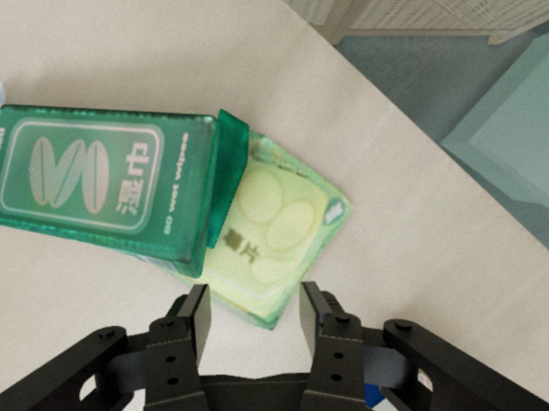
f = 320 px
jaw tip to the dark green package located at (123, 194) distance - 4.3 in
side offset from the jaws to the spot at pixel (23, 235) - 7.5 in to the left
remaining end effector advance to the spot at pixel (23, 235) - 4.6 in
